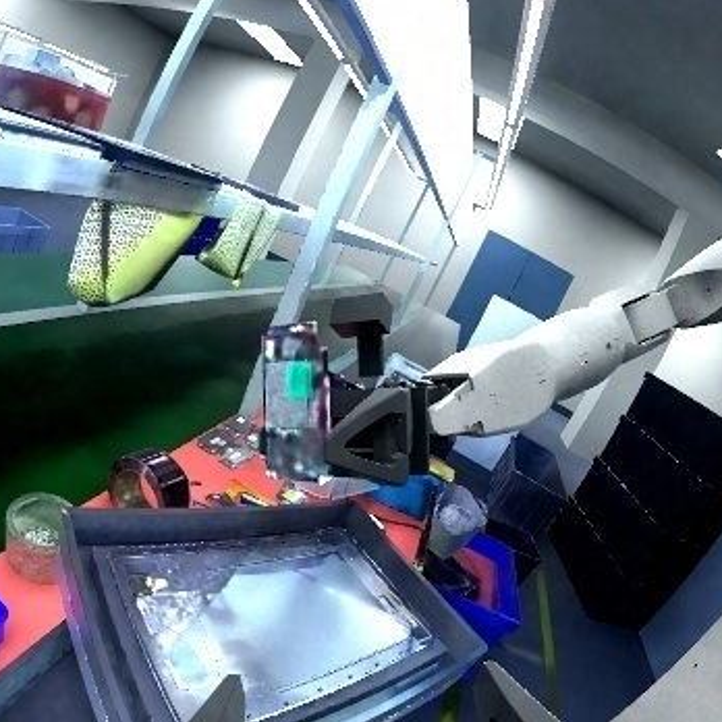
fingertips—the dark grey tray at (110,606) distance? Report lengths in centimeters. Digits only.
24.4
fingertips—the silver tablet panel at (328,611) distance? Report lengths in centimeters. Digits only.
28.2
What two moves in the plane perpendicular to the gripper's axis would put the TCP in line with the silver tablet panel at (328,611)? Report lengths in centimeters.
left by 1.5, down by 18.3
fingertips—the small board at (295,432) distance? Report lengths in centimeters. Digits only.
18.3
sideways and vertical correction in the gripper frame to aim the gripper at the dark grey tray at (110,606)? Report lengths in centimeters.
left by 16.2, down by 12.2
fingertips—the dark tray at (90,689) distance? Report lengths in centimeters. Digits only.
25.2
